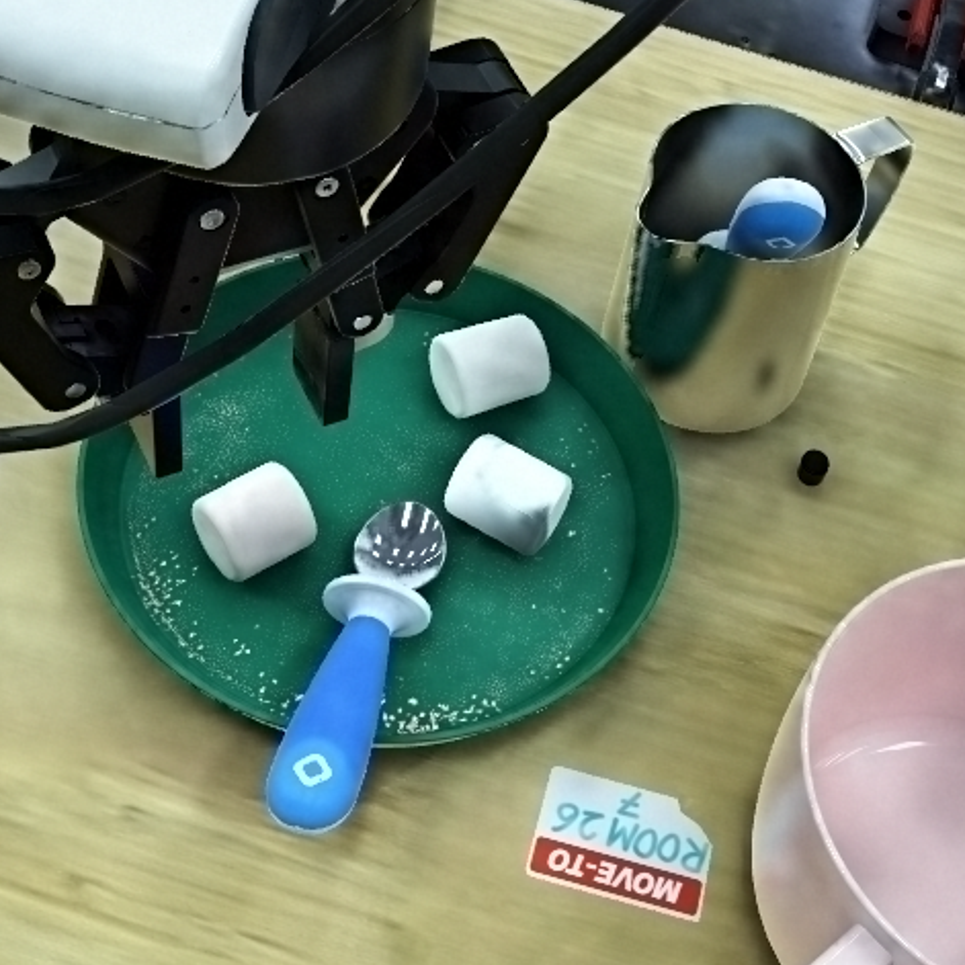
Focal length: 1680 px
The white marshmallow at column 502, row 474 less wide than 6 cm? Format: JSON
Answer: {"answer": true}
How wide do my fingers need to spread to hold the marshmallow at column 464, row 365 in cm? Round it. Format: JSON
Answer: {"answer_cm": 3}
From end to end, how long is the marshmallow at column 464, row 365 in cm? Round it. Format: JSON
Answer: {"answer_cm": 4}
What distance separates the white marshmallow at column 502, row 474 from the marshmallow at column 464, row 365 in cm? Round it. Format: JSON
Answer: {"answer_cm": 4}
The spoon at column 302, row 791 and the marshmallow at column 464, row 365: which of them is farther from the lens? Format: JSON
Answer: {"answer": "marshmallow"}
